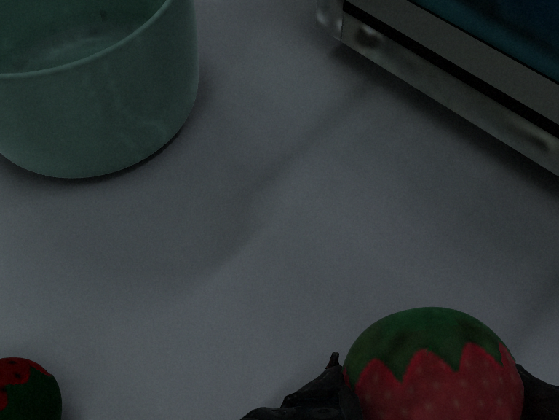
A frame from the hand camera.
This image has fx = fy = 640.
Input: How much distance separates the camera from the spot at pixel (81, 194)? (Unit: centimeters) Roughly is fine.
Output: About 31 centimeters from the camera.
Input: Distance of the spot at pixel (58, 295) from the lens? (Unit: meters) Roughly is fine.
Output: It's 0.28 meters away.
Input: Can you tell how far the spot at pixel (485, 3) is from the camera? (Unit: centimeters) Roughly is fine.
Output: Roughly 26 centimeters.
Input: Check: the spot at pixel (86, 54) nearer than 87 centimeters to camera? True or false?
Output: True.
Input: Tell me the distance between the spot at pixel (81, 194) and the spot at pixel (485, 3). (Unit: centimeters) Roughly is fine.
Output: Around 20 centimeters.
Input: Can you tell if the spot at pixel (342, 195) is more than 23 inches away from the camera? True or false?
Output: False.
